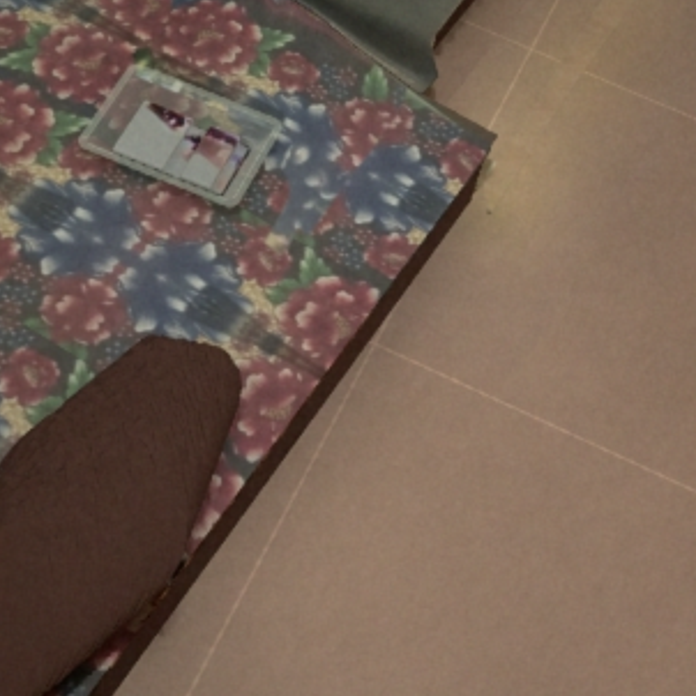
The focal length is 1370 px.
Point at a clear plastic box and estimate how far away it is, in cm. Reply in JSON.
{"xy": [137, 77], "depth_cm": 236.7}
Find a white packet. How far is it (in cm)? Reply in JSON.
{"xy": [141, 134], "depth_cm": 232.1}
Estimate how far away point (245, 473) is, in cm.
201.7
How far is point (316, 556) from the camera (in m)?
2.137
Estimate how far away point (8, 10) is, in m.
2.463
